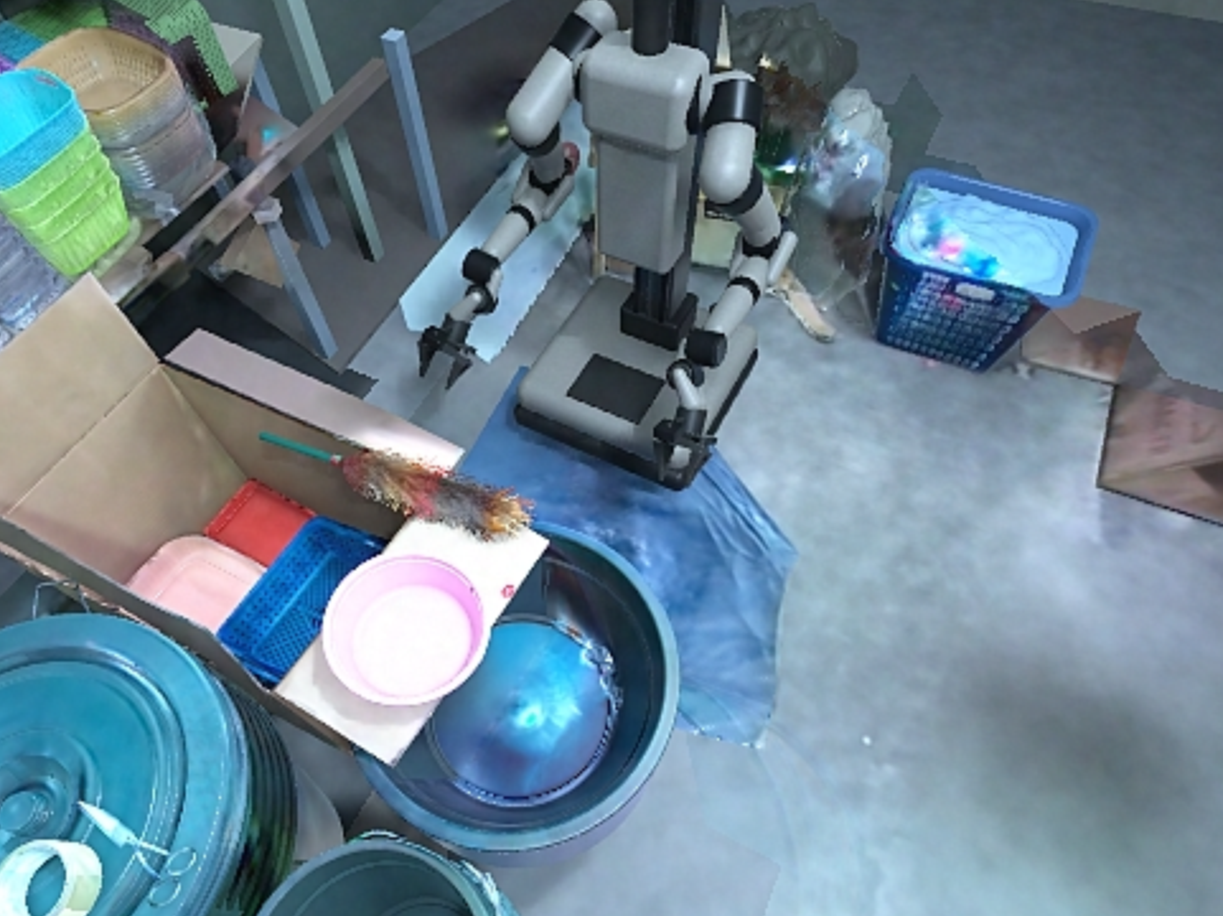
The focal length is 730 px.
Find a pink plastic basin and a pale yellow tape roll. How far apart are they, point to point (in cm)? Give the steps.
Pink plastic basin: at (430, 622), depth ≈ 117.3 cm
Pale yellow tape roll: at (6, 891), depth ≈ 79.5 cm
Difference in the image plane ≈ 47.2 cm
Depth difference = 117.3 − 79.5 = 37.8 cm
Total distance = √(difference in the image plane² + depth difference²) = √(47.2² + 37.8²) = 60.5 cm
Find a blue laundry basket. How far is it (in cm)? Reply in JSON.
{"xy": [985, 260], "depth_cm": 175.2}
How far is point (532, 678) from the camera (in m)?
1.370
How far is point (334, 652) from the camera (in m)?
1.078
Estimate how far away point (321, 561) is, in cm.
161.9
